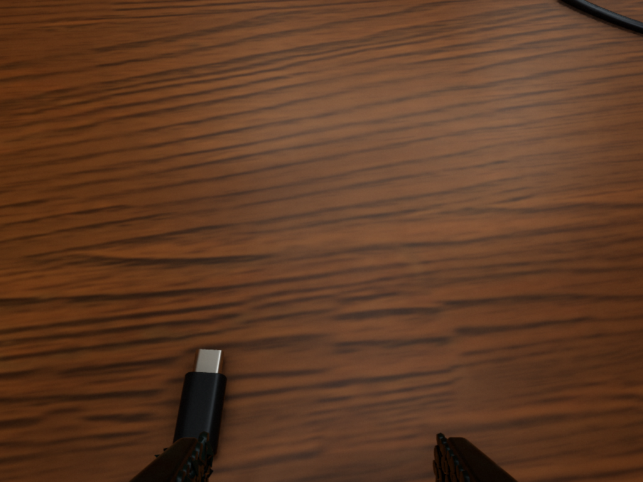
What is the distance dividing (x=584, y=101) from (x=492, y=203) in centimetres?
7.2

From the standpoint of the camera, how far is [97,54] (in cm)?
23.5

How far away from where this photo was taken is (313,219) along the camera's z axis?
195 millimetres

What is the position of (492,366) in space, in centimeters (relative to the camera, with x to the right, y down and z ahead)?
(5.2, 3.8, 16.9)

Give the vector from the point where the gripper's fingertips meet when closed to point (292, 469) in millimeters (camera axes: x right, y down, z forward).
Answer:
(-8, 23, 55)

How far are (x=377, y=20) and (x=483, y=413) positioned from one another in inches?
7.07

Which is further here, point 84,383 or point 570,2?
point 570,2

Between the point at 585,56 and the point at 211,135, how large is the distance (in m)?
0.169

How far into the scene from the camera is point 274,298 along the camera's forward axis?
7.00 inches

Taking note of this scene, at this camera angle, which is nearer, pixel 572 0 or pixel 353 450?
pixel 353 450

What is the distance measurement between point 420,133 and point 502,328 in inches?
3.30

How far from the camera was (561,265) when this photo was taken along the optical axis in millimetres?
189

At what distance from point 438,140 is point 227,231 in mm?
90

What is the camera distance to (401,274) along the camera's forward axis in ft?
0.606

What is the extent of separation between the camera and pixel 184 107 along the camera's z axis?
0.221m

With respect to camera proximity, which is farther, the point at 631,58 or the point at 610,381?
the point at 631,58

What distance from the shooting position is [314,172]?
0.676 ft

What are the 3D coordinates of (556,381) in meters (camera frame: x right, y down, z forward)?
(0.070, 0.042, 0.167)

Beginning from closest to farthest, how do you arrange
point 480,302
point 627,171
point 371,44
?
point 480,302
point 627,171
point 371,44

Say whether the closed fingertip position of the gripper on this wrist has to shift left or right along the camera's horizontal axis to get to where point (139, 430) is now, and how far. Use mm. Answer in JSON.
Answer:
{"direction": "left", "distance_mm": 51}

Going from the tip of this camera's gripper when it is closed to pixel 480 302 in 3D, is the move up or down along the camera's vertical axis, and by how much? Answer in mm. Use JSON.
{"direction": "up", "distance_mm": 19}

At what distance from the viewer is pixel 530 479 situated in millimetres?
152

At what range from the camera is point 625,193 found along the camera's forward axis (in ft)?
0.681

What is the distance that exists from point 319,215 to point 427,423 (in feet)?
0.255

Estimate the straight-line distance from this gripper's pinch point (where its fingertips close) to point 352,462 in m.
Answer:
0.061

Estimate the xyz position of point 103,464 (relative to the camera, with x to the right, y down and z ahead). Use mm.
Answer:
(-58, 60, 149)

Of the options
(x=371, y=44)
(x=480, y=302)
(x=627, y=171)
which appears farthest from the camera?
(x=371, y=44)
